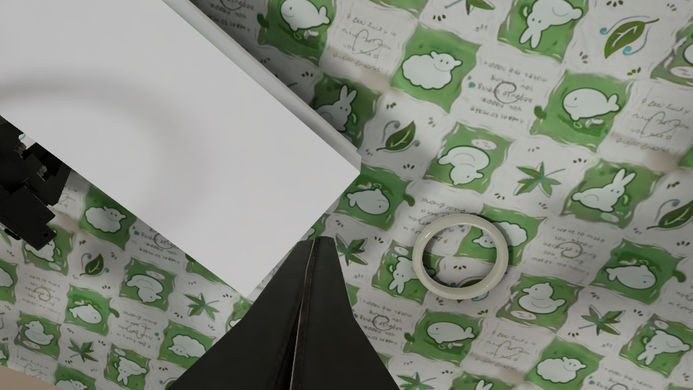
the spot at [252, 268] further from lens than the spot at [351, 287]
(yes/no)
=> no
What depth would a depth sensor at the camera report for the pale jade bangle near [432, 285]?
=> 272 millimeters
In this image, which is closer: the spot at [179, 347] or the spot at [488, 293]?
=> the spot at [488, 293]
How far does the camera sit from the spot at [79, 376]?
=> 357 millimeters
How far from the camera would you say the spot at [342, 157] is?
=> 178 millimeters
The spot at [27, 184] is how far from the camera?
=> 225 millimeters
